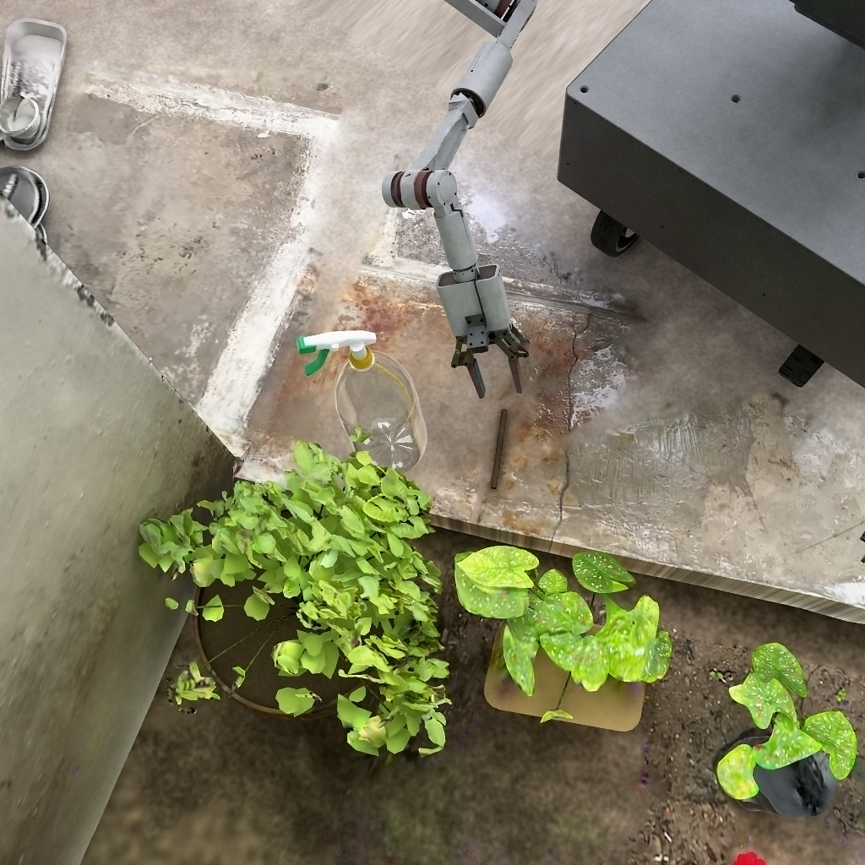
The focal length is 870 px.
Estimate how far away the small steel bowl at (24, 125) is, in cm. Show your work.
True span ≈ 8.6 cm
Edge pixels: (19, 95), (19, 138)
Apparent span = 138 - 95 = 43 px
Depth = focal length * true span / apparent span = 870 * 8.6 / 43 = 174.0 cm
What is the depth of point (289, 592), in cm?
109.1
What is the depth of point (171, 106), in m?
1.707
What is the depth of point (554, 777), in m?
1.330
